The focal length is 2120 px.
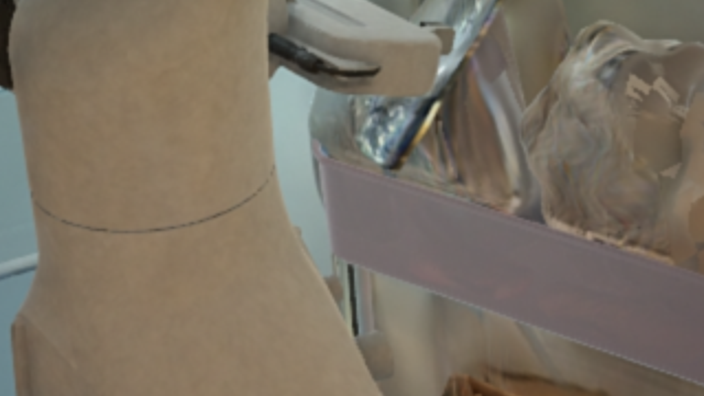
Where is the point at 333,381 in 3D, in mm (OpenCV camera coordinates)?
(-8, 79, 922)

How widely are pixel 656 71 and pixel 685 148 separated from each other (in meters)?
0.050

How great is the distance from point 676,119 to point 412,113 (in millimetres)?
173

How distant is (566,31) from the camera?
54.22 inches

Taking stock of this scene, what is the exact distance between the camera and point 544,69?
4.570 ft

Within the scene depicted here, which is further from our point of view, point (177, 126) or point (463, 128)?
point (463, 128)

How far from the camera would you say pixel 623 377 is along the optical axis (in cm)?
153.2

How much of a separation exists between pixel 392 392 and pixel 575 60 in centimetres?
39.0

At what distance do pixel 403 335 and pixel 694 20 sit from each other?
0.376 m

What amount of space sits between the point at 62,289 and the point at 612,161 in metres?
0.464

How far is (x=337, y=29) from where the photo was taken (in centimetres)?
121.3

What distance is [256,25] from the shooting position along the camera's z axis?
904mm

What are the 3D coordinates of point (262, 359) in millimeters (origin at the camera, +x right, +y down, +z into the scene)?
(-38, 69, 914)

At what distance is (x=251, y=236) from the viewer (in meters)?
0.933

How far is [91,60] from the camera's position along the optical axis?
877 mm

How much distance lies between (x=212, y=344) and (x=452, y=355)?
0.740 meters

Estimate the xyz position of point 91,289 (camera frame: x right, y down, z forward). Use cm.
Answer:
(-11.3, 3.9, 92.5)

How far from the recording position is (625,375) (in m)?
1.530

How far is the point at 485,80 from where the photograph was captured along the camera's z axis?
136.4cm
